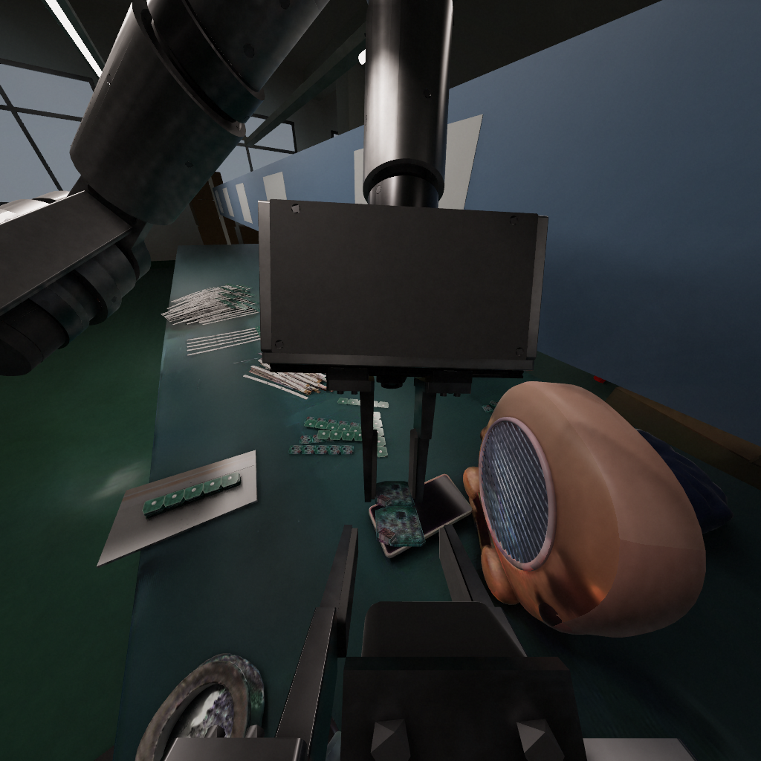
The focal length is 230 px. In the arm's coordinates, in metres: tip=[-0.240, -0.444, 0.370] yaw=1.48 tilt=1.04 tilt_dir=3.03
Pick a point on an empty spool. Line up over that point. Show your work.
Empty spool: at (212, 675)
Spot straight below the gripper: (377, 635)
Error right in the image ≈ -0.176 m
Error up in the image ≈ -0.035 m
Image right, in the arm's axes = (cos(yaw), sin(yaw)) = (cos(1.48), sin(1.48)) = (0.091, 0.996)
Image up, in the arm's axes = (-sin(yaw), cos(yaw)) = (-0.996, 0.091)
Move = error right × image right + error up × image up = -0.176 × (0.091, 0.996) + (-0.035) × (-0.996, 0.091) = (0.019, -0.178) m
Goal = tip + move = (-0.240, -0.444) + (0.019, -0.178) = (-0.221, -0.622) m
Length of the move = √(0.019² + (-0.178)²) = 0.179 m
Lined up to begin with (within 0.02 m)? 0.179 ≥ 0.02, so no
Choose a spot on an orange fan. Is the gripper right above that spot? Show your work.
Orange fan: at (574, 525)
Spot straight below the gripper: (377, 635)
Error right in the image ≈ 0.177 m
Error up in the image ≈ 0.048 m
Image right, in the arm's axes = (cos(yaw), sin(yaw)) = (cos(1.48), sin(1.48)) = (0.091, 0.996)
Image up, in the arm's axes = (-sin(yaw), cos(yaw)) = (-0.996, 0.091)
Move = error right × image right + error up × image up = 0.177 × (0.091, 0.996) + 0.048 × (-0.996, 0.091) = (-0.032, 0.181) m
Goal = tip + move = (-0.240, -0.444) + (-0.032, 0.181) = (-0.272, -0.263) m
Length of the move = √((-0.032)² + 0.181²) = 0.184 m
Lined up (within 0.02 m)? 0.184 ≥ 0.02, so no
